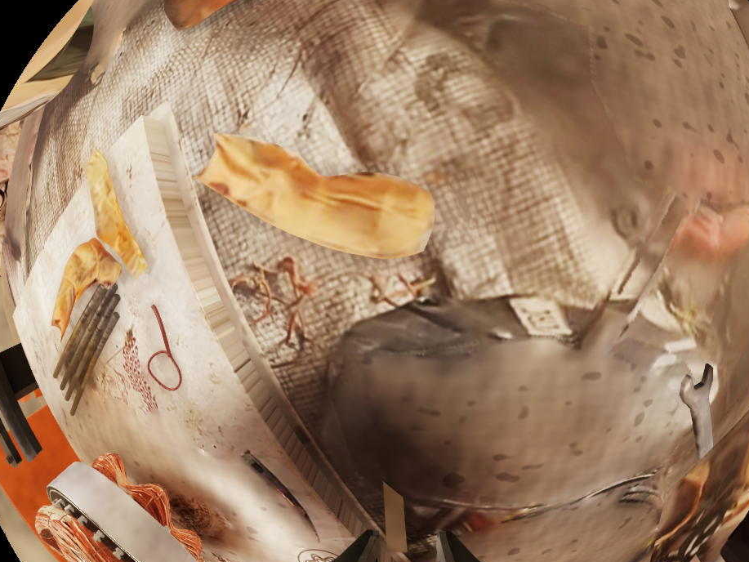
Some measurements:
In the tool frame, the point at (133, 307) is offset from the fingertips by 12 centimeters left, 9 centimeters up and 1 centimeter forward.
For a straight-on approach to the point at (173, 418), shift the end effector 12 centimeters left and 4 centimeters up.
For the fingertips to be even with the flat tan strip located at (395, 510), the arm must advance 4 centimeters.
Relative to the gripper, the point at (296, 536) is on the left.
Counting only the direction the gripper points, the point at (296, 536) is ahead of the jaw tips by 3 centimeters.
Measured in the wrist cam image, the point at (296, 536)'s vertical distance from the end effector's aim line is 3 centimeters down.
Looking down the gripper's axis, the fingertips are behind the point at (173, 418) by 2 centimeters.
